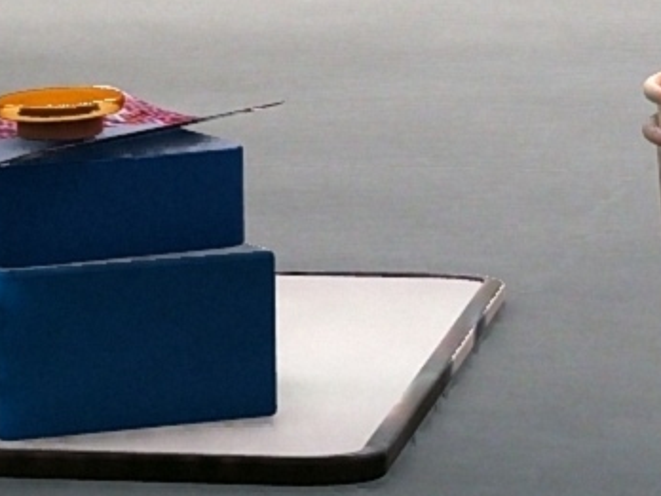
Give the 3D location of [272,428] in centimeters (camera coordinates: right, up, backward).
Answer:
(-1.3, -3.9, -81.2)

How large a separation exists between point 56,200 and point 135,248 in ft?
0.07

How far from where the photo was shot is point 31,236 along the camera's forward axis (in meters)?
0.80

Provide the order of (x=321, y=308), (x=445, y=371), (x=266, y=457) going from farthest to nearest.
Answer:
1. (x=321, y=308)
2. (x=445, y=371)
3. (x=266, y=457)

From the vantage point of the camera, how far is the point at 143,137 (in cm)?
83.7

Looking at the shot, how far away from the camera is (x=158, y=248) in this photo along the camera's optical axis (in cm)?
81.3

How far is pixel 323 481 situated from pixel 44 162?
0.09m

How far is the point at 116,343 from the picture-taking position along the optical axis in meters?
0.81

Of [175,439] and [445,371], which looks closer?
[175,439]

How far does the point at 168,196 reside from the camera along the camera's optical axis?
2.666ft

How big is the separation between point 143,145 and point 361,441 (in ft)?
0.28

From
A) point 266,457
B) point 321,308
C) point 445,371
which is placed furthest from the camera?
point 321,308

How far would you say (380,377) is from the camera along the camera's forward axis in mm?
866

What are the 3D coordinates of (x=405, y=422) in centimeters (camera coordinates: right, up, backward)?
(1.6, -3.8, -81.3)

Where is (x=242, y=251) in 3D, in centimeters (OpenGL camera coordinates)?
(-1.9, -0.1, -81.6)

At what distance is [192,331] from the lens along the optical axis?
2.663ft

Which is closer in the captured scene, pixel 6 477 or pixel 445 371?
pixel 6 477

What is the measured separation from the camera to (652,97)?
0.69 meters

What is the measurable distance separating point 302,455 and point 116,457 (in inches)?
1.53

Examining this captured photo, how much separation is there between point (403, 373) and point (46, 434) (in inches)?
4.08

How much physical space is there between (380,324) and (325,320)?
1.5cm

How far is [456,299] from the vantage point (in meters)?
0.96
